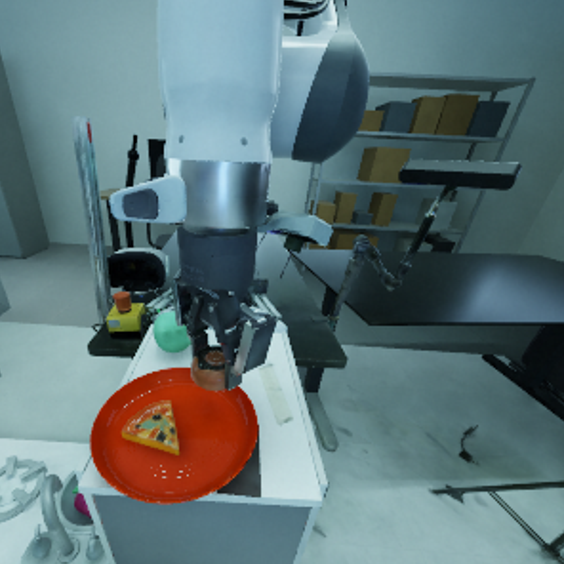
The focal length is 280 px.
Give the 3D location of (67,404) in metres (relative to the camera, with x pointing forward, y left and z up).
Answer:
(1.137, 1.065, -0.602)

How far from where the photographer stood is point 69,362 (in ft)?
4.567

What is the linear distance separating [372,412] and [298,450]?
1353mm

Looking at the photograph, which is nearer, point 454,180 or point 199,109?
point 199,109

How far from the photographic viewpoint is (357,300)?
1029mm

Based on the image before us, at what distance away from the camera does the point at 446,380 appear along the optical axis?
187.7 centimetres

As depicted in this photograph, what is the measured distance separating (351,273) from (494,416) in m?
1.442

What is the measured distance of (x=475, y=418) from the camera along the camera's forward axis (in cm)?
160.7

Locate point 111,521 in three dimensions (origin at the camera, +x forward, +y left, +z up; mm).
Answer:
(267, 203, -282)

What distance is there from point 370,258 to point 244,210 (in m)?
0.555

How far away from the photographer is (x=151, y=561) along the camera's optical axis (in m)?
0.310

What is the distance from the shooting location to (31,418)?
3.379 feet

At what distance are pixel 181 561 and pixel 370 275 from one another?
1141 millimetres

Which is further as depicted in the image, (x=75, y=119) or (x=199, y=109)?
(x=75, y=119)

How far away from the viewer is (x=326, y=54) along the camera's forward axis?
0.269 metres

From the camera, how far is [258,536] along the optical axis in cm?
30.8

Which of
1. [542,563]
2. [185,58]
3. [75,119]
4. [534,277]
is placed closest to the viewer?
[185,58]
